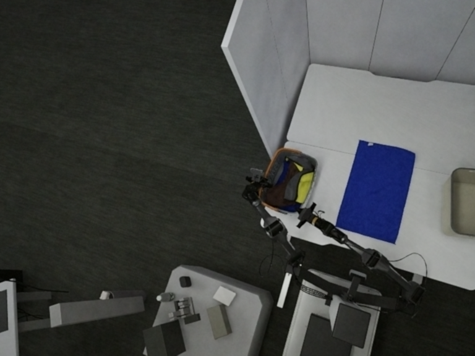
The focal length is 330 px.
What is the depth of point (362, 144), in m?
2.102
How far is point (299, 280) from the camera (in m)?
2.668
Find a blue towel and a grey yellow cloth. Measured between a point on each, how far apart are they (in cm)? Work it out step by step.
Blue towel: at (378, 172), depth ≈ 203.1 cm
Grey yellow cloth: at (293, 185), depth ≈ 199.8 cm
Difference in the image plane ≈ 52.5 cm
Depth difference = 203.1 − 199.8 = 3.3 cm
Distance = √(difference in the image plane² + depth difference²) = √(52.5² + 3.3²) = 52.6 cm
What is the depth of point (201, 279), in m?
2.324
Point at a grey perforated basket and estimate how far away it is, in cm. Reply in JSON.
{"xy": [278, 159], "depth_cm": 209.4}
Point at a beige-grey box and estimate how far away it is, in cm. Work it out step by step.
Pixel: (223, 326)
Edge pixels: (210, 324), (228, 319)
Size in the image = √((228 − 210)² + (324 − 319)²) = 19 px
Physical size ≈ 12.5 cm
Distance from the camera = focal length × physical size / size in the image = 330 × 12.5 / 19 = 217.1 cm
